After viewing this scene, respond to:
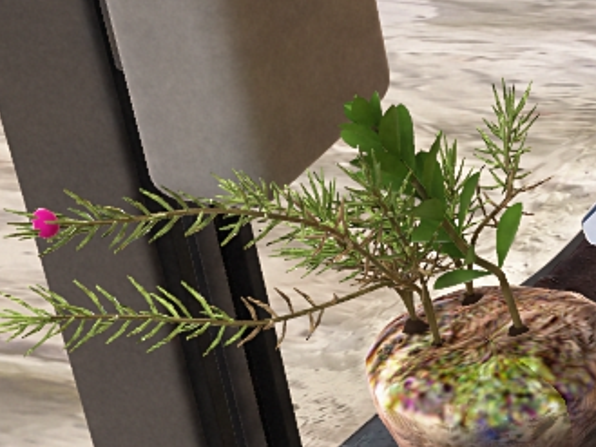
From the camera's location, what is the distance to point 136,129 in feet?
4.962

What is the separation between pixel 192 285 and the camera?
1.573 metres

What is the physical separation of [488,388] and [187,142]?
0.944 ft

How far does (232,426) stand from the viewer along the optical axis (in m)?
1.631

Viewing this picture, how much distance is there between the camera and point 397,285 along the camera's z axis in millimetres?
1244

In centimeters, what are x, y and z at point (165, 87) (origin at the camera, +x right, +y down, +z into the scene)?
(-7.8, -8.0, 141.8)

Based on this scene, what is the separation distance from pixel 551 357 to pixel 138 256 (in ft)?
1.284

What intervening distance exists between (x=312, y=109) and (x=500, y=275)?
23.8 cm

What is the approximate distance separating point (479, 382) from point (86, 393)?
48.3 centimetres

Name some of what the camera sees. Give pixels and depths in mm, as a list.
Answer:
- broad leaved plant (395, 145): 1227 mm
- brown plant holder (566, 391): 1229 mm
- green plant stem (509, 187): 1329 mm

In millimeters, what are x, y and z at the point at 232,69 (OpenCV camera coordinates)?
(-38, -89, 1392)

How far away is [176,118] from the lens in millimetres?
1426

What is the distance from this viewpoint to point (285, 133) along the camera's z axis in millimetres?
1435

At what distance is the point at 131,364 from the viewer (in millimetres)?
1618

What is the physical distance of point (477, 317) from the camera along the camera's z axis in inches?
51.26
